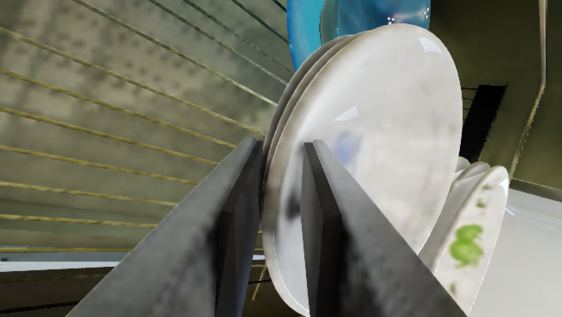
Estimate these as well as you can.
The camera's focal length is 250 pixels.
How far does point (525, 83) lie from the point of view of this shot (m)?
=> 0.457 meters.
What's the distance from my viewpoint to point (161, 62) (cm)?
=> 23.1 centimeters.
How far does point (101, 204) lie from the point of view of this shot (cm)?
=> 23.4 centimeters.
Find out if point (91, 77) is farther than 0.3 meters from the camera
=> No.
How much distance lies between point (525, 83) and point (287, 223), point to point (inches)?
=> 24.6 inches.
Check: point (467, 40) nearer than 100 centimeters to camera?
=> Yes.
